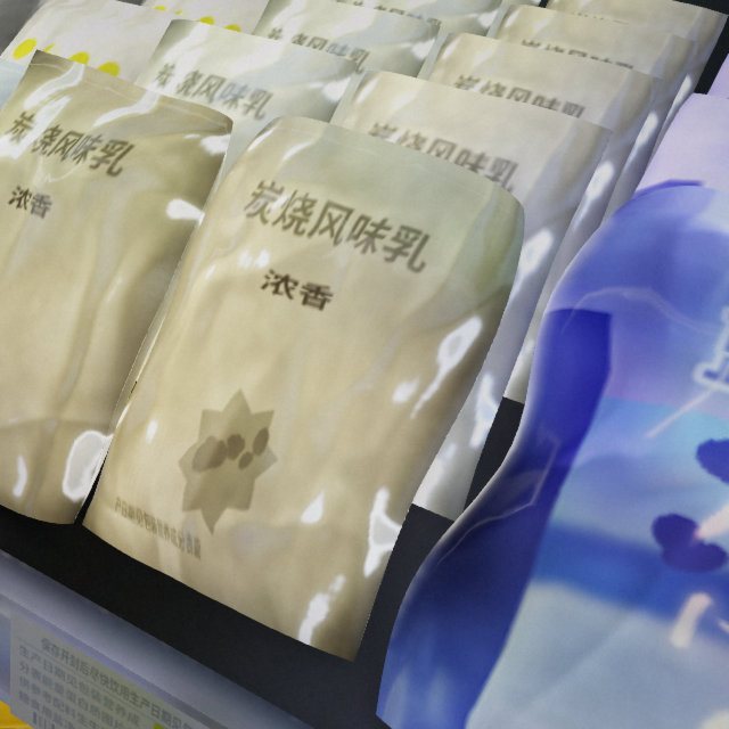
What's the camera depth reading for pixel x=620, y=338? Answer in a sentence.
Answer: The range from the camera to pixel x=620, y=338 is 19.0 cm.
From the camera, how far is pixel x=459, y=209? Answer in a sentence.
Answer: Pixel x=459, y=209 lies at roughly 21.5 cm from the camera.
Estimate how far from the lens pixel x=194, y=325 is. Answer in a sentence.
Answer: The range from the camera to pixel x=194, y=325 is 21.6 cm.
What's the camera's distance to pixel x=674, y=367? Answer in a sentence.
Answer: From the viewpoint of this photo, pixel x=674, y=367 is 18.0 cm away.
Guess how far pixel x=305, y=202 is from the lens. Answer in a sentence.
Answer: The depth of pixel x=305, y=202 is 21.6 cm.
